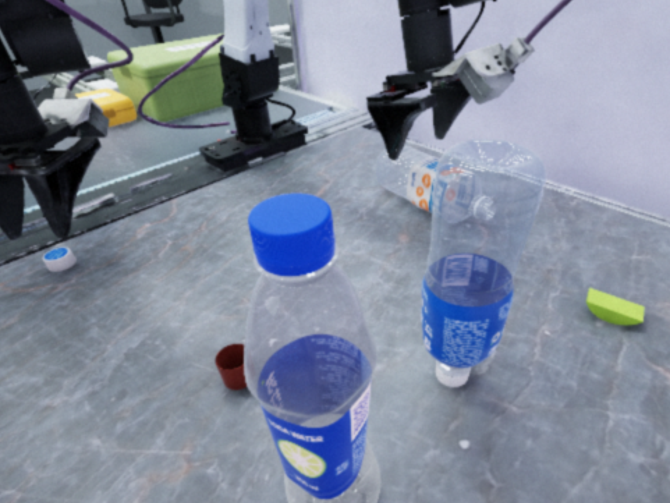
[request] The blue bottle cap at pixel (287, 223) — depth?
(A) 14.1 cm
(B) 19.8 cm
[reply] A
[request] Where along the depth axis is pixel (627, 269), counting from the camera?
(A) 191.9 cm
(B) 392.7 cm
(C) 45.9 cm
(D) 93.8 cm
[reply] C
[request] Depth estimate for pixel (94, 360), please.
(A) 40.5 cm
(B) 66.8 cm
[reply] A
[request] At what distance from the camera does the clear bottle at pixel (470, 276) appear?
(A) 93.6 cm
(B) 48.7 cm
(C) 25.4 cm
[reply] C
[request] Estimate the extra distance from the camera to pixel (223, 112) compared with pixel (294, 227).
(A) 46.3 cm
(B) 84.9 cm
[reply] B
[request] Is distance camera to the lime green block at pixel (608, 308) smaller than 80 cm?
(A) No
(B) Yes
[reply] B
